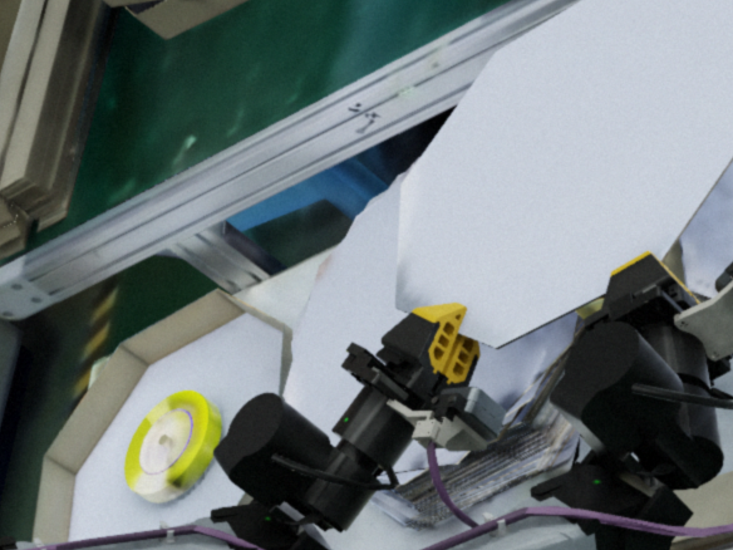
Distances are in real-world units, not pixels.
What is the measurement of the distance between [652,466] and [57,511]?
3.330ft

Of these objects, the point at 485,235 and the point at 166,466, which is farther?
the point at 166,466

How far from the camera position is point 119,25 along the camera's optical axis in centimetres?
241.9

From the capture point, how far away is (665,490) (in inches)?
52.15

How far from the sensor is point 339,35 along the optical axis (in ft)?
6.782

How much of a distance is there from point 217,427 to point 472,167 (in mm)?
519

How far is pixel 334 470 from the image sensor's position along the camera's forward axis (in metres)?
1.568

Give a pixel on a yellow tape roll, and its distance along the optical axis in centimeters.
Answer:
[173,467], 209.3 centimeters

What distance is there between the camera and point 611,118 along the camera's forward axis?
1.630m

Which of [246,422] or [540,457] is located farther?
[540,457]

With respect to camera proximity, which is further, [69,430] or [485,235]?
[69,430]

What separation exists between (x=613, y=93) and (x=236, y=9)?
70.5 centimetres

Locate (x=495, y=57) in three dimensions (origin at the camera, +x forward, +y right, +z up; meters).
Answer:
(1.801, 0.115, 0.195)

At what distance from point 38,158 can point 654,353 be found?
1.101m

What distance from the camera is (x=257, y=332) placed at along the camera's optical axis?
216.7cm

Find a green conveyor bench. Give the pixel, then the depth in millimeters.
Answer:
(374,18), 2039 millimeters

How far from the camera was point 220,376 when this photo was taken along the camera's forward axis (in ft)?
7.123

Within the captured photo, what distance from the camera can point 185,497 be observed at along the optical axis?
2.096 metres

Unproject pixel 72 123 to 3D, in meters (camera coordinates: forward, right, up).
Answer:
(2.313, -0.338, 0.174)
